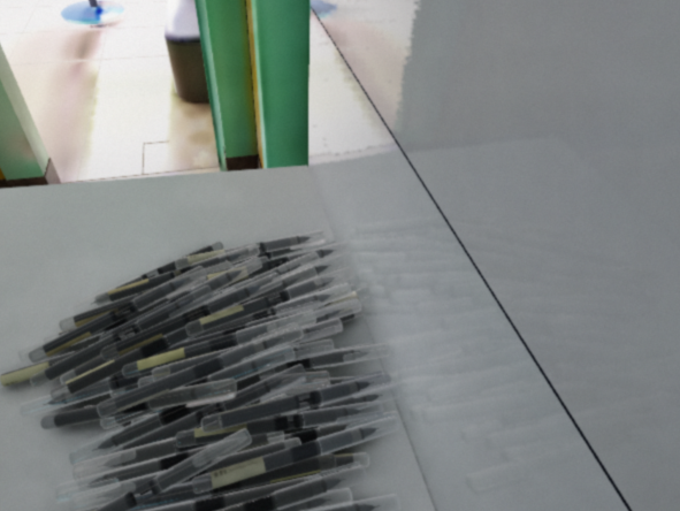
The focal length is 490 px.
excess range of pixel (292, 192) relative to the loose pen @ (254, 505) (m)	0.261
pixel (351, 40) z distance from camera (m)	0.357
pixel (625, 442) → the loose pen @ (254, 505) length (m)	0.219
line length pixel (391, 475) to pixel (514, 258) (m)	0.206
sensor-to-pixel (241, 426) distance (m)	0.312
depth to pixel (625, 442) (m)	0.147
est. distance pixel (241, 426) to pixel (354, 115) (m)	0.235
range pixel (292, 192) to pixel (351, 40) (m)	0.221
